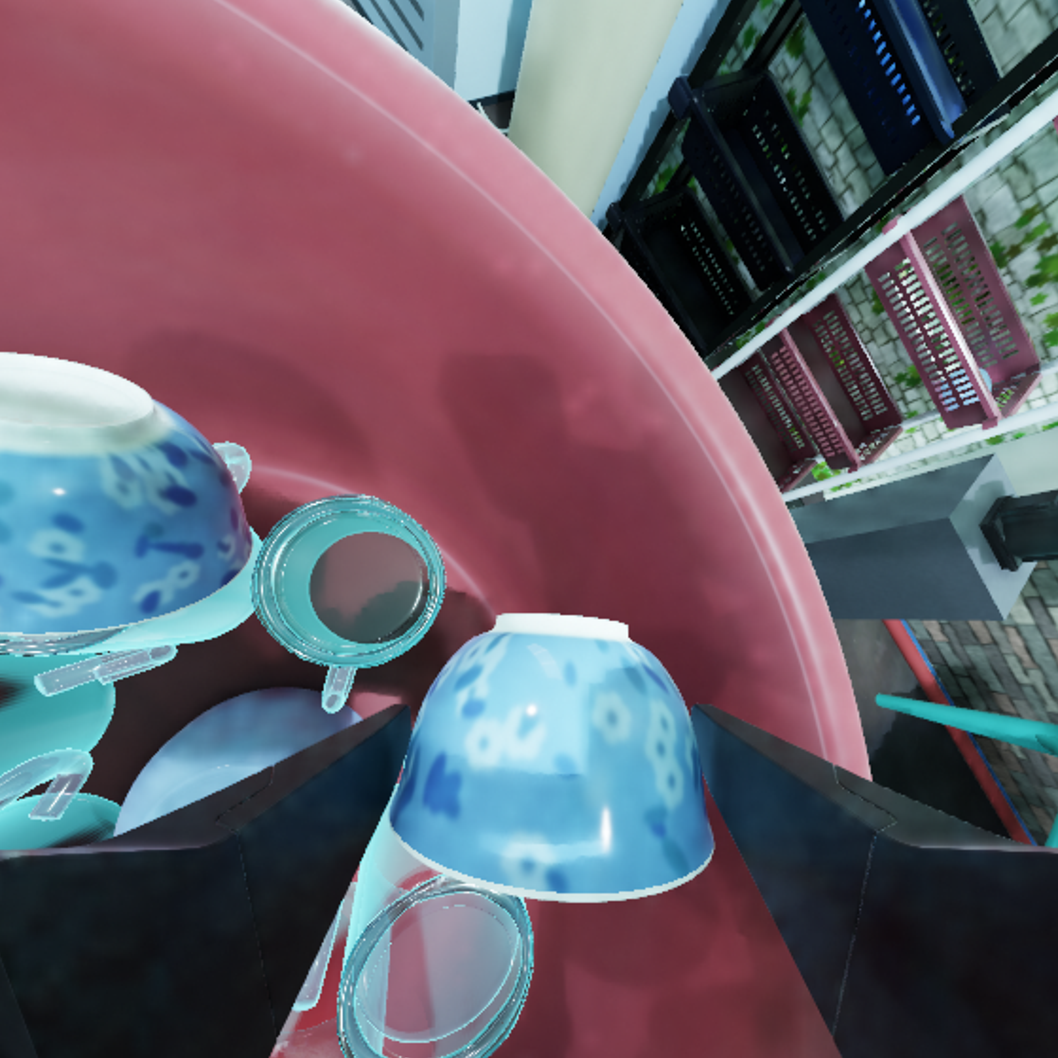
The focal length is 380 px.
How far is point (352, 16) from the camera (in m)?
0.074
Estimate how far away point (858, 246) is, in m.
0.929
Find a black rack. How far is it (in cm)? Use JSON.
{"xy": [758, 211], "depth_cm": 78.6}
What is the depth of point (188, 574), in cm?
11.7
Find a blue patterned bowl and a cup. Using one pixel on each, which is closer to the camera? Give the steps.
Blue patterned bowl: at (595, 812), depth ≈ 6.7 cm
Cup: at (320, 591), depth ≈ 13.0 cm
Compare the depths: 6.7 < 13.0
Closer: blue patterned bowl
